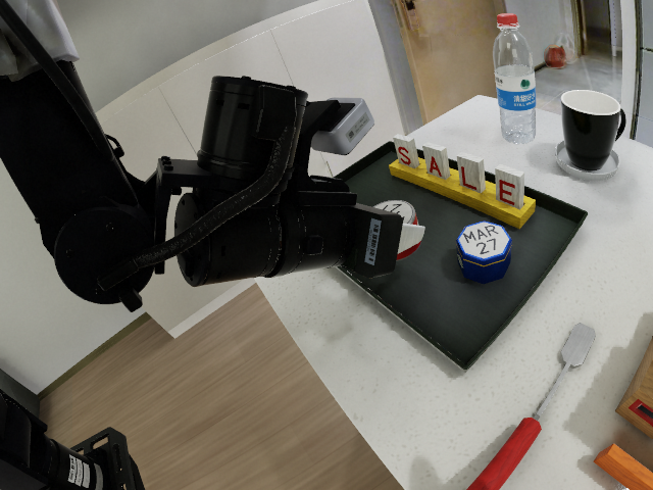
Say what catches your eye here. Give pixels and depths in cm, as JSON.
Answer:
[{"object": "orange wooden bar", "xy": [633, 471], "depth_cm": 12.2}, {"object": "clear water bottle", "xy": [521, 114], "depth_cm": 42.9}, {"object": "cup", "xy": [595, 121], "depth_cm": 30.8}, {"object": "yellow bar", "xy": [462, 196], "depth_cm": 40.1}]

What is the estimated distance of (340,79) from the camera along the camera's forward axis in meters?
1.468

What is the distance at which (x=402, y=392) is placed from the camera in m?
0.271

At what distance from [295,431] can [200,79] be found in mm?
1393

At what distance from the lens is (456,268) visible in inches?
13.46

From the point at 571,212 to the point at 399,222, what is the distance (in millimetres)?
250

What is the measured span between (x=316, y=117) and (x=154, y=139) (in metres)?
1.233

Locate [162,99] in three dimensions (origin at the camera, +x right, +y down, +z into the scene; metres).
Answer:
(-0.641, -0.569, 1.128)

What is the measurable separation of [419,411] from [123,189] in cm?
26.9

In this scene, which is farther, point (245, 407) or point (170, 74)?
point (245, 407)

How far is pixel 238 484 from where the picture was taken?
3.221ft

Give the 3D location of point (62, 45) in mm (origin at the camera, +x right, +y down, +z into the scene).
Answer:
(-120, -90, 100)

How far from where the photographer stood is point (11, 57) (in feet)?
0.263

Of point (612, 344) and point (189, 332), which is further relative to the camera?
point (189, 332)

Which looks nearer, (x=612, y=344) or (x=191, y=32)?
(x=612, y=344)

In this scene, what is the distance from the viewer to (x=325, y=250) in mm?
231

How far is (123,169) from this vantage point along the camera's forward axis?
0.166 meters

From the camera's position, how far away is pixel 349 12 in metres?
1.319
